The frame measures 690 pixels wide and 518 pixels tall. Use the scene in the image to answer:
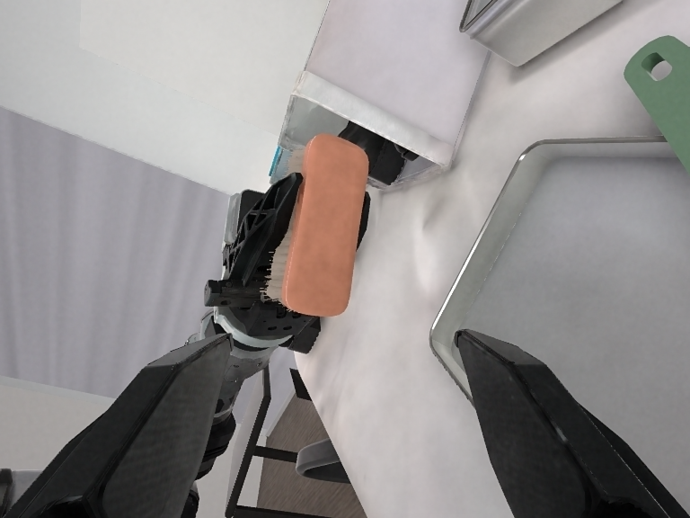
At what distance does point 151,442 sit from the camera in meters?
0.06

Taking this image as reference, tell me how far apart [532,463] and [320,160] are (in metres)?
0.14

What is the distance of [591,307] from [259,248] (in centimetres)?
17.1

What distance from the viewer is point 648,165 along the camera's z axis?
165 millimetres

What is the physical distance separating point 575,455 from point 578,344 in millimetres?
146

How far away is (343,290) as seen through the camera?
166 mm

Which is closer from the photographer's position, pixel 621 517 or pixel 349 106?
pixel 621 517

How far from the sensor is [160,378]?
2.47 inches

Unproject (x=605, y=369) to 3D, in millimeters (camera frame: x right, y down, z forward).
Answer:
(118, 50, 152)

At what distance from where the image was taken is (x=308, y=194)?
0.16 metres

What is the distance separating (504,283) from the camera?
0.23 metres

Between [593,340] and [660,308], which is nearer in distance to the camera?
[660,308]

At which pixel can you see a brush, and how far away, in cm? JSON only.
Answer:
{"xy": [336, 197], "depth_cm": 16.4}

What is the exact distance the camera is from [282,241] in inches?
6.68

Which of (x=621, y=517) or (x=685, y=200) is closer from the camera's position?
(x=621, y=517)

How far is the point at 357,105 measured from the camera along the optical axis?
32.1cm

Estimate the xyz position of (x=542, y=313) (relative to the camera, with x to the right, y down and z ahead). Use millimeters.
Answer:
(113, 31, 192)
